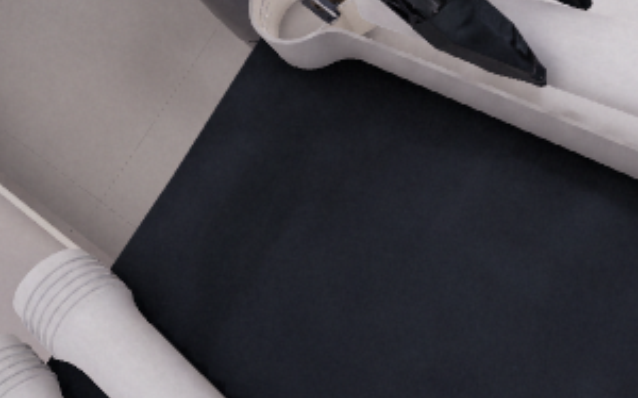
From where the picture was taken, the surface at (145,60) is about 55.9 inches away.
The surface at (96,84) and the surface at (634,41) are 54.9 inches apart.
Measured from the camera, the surface at (551,98) is 13.5 inches away.
The camera's distance to the surface at (139,145) comes out to 54.0 inches.
The surface at (634,41) lies at roughly 8.4 inches from the camera.
